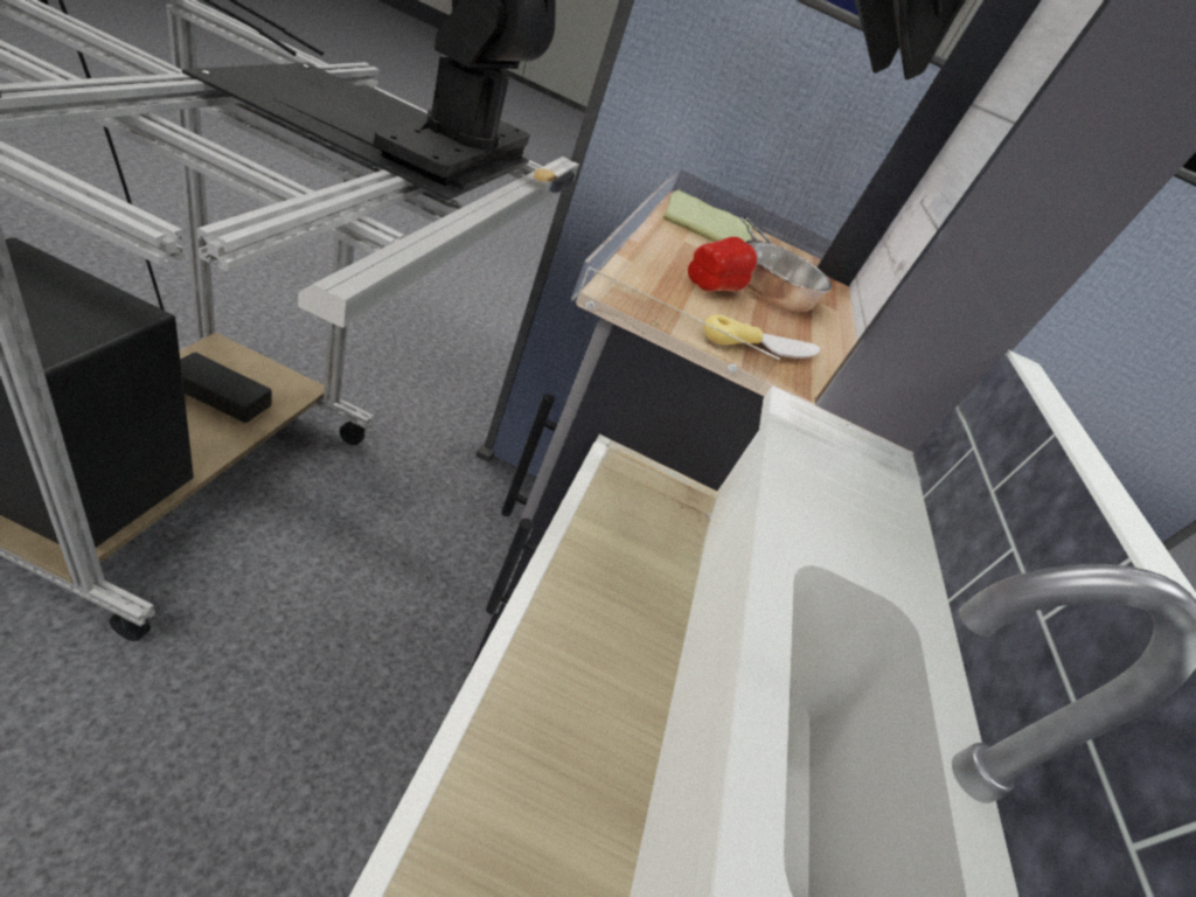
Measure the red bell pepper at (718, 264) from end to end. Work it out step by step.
Actual size: about 6.2 cm
Edge pixels: (688, 265), (756, 263)
Size in pixels = sqrt((756 - 688)^2 + (265 - 263)^2) = 68 px
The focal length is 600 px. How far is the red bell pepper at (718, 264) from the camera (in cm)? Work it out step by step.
Distance from the camera = focal length * actual size / size in pixels = 600 * 6.2 / 68 = 54.7 cm
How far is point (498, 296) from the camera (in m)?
1.652
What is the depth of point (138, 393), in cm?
65.8
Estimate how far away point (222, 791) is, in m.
0.653
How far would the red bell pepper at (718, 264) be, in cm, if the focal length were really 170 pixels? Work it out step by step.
Distance from the camera = focal length * actual size / size in pixels = 170 * 6.2 / 68 = 15.5 cm
